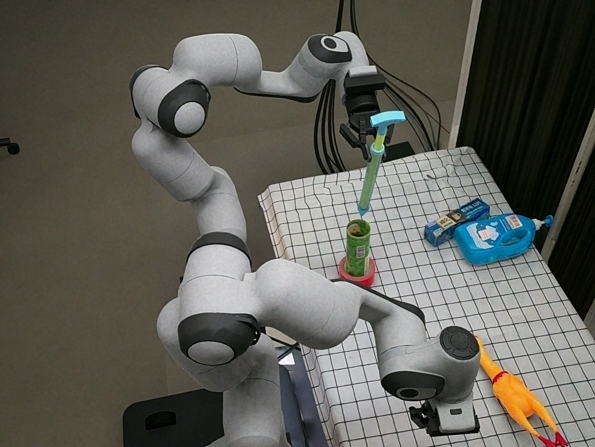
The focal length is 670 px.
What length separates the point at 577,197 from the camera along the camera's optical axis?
228.3cm

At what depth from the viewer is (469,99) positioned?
2.55 metres

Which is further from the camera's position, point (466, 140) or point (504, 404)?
point (466, 140)

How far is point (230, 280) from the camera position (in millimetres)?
1003

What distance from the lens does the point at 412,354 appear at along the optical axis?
1.17 meters

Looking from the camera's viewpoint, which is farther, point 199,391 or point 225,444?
point 199,391

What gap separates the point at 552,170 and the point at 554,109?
0.24 metres

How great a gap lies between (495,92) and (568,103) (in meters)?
0.32

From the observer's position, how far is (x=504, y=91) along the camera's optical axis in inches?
93.44

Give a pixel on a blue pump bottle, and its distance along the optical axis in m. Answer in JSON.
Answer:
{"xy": [515, 237], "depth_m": 1.930}

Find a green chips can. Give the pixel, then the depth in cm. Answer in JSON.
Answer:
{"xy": [360, 227], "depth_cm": 179.0}

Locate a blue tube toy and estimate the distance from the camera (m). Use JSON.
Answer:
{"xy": [366, 192], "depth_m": 1.616}

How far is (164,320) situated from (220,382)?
0.511 ft

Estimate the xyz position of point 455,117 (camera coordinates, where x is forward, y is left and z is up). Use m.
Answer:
(2.638, -0.623, 0.419)

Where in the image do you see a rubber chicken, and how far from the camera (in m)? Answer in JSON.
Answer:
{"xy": [512, 399], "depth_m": 1.565}

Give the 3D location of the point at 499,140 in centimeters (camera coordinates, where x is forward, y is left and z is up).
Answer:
(250.8, -76.0, 31.1)

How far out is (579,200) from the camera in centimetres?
224.8

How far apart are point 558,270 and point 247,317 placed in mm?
1784

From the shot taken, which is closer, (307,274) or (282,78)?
(307,274)

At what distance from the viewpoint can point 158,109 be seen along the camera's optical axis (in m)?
1.32

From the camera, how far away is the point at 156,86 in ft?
4.39
